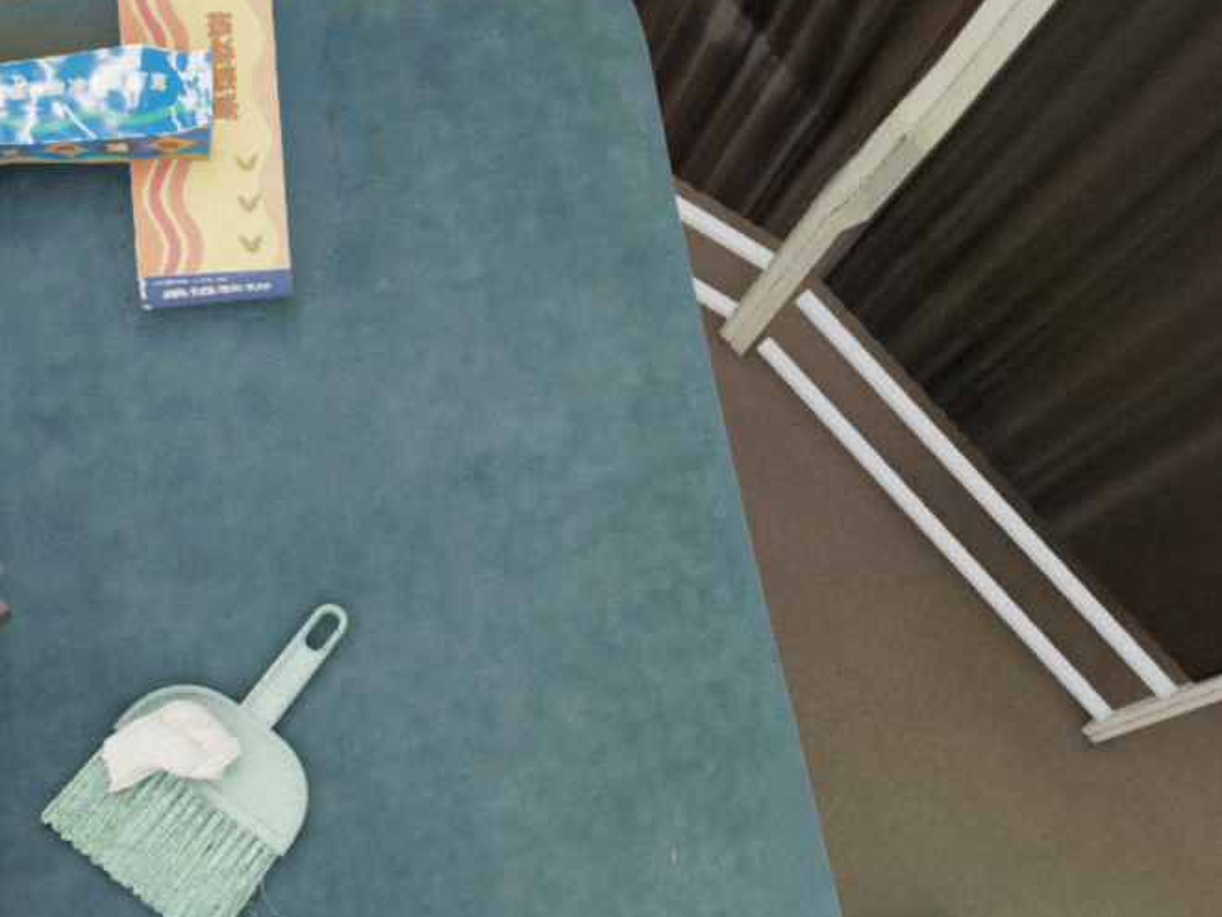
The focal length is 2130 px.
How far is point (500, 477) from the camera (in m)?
1.292
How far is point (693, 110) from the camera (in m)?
1.808
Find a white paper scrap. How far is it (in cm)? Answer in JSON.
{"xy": [141, 753], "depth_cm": 116.7}
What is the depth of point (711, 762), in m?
1.257
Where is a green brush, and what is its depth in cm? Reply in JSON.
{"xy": [269, 766], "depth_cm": 119.8}
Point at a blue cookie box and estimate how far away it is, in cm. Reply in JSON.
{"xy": [147, 99], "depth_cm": 122.8}
